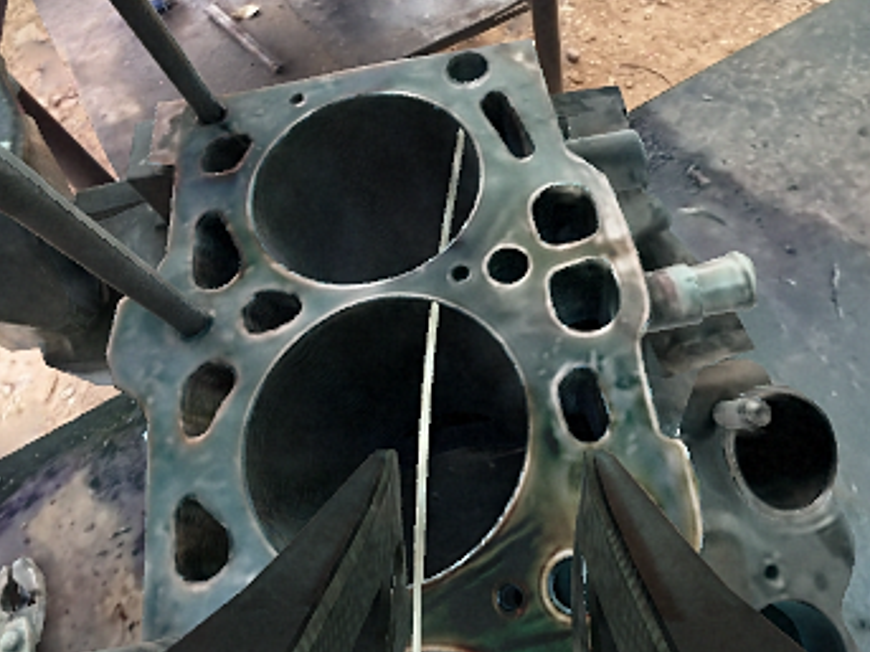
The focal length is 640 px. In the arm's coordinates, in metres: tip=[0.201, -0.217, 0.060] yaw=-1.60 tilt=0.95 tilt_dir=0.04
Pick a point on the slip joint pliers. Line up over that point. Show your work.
Slip joint pliers: pixel (21, 630)
Where the gripper would land: (515, 535)
Error right in the image ≈ -0.290 m
Error up in the image ≈ -0.020 m
Image right, in the arm's axes = (cos(yaw), sin(yaw)) = (cos(-1.60), sin(-1.60)) = (-0.029, -1.000)
Image up, in the arm's axes = (-sin(yaw), cos(yaw)) = (1.000, -0.029)
Move = error right * image right + error up * image up = -0.290 * (-0.029, -1.000) + (-0.020) * (1.000, -0.029) = (-0.012, 0.291) m
New position = tip + move = (0.201, -0.217) + (-0.012, 0.291) = (0.189, 0.074) m
Distance to move = sqrt((-0.012)^2 + 0.291^2) = 0.291 m
Lined up before moving (within 0.02 m)? 0.291 >= 0.02, so no
